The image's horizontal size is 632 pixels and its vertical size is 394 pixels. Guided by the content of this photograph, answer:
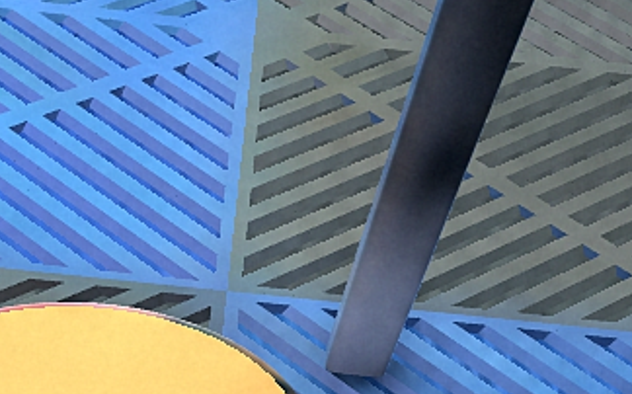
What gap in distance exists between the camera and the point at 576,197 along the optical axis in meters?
1.107

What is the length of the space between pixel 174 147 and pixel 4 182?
2.87 inches

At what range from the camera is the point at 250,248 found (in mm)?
1053

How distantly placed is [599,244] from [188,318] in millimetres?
172

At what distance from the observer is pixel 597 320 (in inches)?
40.77

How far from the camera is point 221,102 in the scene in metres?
1.142

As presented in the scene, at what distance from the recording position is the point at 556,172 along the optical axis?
44.18 inches

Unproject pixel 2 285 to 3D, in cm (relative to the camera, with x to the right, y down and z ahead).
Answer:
(-11.4, 3.2, 101.7)

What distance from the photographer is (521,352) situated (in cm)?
101.6

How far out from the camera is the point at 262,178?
3.597ft

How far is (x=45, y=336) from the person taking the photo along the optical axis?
945mm

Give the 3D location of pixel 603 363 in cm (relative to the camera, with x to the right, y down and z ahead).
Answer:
(10.4, 6.0, 101.3)

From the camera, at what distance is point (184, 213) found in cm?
107.7

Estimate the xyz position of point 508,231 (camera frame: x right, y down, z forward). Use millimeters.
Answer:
(74, 13, 1082)

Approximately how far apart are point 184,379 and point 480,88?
0.453 feet
